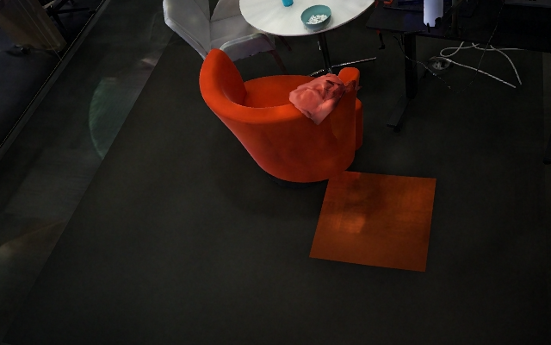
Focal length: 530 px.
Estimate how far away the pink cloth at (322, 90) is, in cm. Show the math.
Actual span: about 18.1 cm
Opposite edges: (313, 79), (336, 106)
Span in pixels = sqrt((336 - 313)^2 + (106 - 79)^2) = 35 px
Depth = focal length * actual span / span in pixels = 530 * 18.1 / 35 = 274.1 cm
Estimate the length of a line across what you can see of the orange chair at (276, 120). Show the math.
Actual span: about 60.4 cm
Opposite edges: (263, 168), (290, 75)
Span in pixels = sqrt((290 - 263)^2 + (168 - 75)^2) = 97 px
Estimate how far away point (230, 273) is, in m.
3.037
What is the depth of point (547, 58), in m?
3.444
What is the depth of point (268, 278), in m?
2.962
